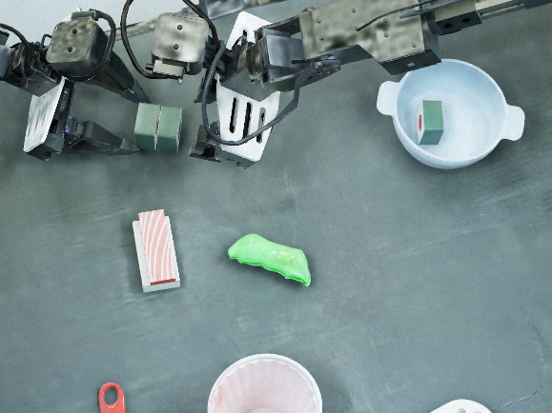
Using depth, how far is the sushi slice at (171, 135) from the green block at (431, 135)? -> I get 0.3 meters.
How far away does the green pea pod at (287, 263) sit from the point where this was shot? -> It's roughly 1.3 meters from the lens.
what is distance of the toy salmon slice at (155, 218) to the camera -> Roughly 1.3 meters.
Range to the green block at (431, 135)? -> 1.3 meters or so.
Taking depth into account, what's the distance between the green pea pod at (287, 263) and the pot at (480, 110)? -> That's roughly 0.3 meters.
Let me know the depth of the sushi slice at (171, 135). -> Looks like 1.3 meters.
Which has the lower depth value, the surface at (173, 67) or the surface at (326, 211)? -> It looks like the surface at (173, 67) is nearer.
